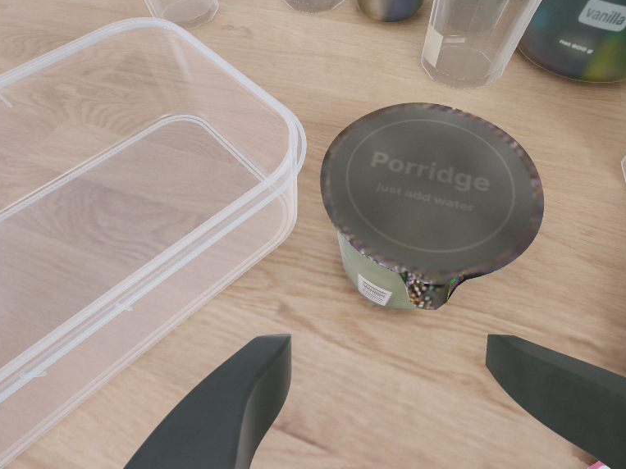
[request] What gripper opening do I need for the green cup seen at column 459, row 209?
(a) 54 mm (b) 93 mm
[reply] (b) 93 mm
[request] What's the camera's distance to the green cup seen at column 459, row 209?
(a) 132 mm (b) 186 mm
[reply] (a) 132 mm
